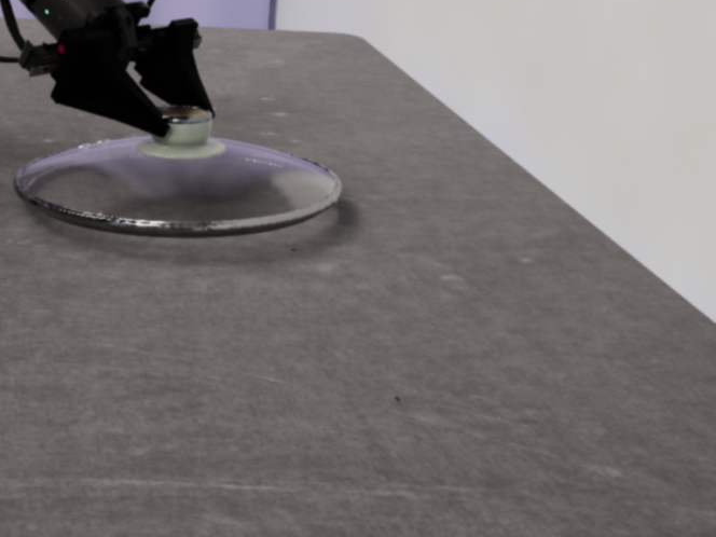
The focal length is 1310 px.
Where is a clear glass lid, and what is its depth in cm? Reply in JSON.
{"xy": [193, 196], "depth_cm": 87.0}
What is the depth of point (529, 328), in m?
0.787
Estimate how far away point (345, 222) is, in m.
0.949
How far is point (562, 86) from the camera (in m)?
1.096
